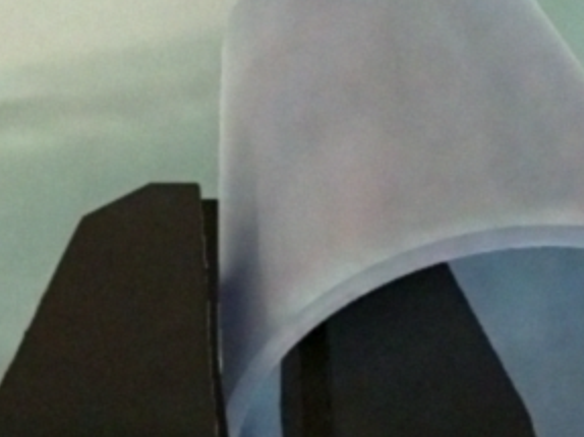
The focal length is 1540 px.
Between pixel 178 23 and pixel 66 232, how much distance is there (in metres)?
0.041

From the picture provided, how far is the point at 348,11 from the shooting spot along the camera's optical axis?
0.158 meters

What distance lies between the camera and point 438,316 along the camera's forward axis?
0.430ft

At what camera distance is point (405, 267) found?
0.123 m

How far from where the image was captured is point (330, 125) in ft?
0.469

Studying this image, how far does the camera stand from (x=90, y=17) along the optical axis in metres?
0.261

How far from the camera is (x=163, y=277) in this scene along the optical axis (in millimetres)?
133

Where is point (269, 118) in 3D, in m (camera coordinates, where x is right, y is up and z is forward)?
(-0.002, 0.010, 0.152)

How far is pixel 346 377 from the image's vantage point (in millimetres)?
124

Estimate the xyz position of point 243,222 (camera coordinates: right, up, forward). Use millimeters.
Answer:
(-5, 0, 146)

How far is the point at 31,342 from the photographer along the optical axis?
126mm

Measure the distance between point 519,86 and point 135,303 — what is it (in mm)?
42

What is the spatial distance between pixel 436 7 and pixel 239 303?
1.51 inches

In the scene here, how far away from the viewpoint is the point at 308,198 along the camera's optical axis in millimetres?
137

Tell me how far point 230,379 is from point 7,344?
0.112 m

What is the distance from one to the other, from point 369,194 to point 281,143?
0.69 inches

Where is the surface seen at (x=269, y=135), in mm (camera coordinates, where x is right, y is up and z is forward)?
(-2, 8, 150)
